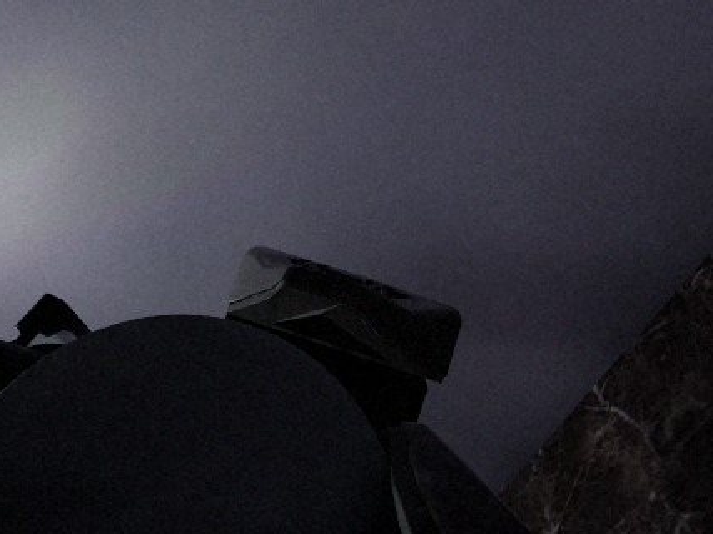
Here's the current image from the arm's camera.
If you measured straight from the spot at (x=216, y=526) to the spot at (x=341, y=394) with a ruler, what would you get?
Answer:
19 mm.
What depth would a depth sensor at the camera report for the spot at (x=216, y=526)?
Answer:
69 mm.
What's the depth to the spot at (x=244, y=418)?
Answer:
73 mm.
What is the direct line distance between the spot at (x=244, y=418) and the spot at (x=40, y=424)?
Answer:
22 mm.
Estimate the camera's range to the spot at (x=264, y=309).
Answer:
160 mm.
Tell me the distance between the spot at (x=695, y=406) and the spot at (x=241, y=453).
Answer:
498 mm.
What is the depth value of the spot at (x=40, y=424)?
Answer:
72 mm.
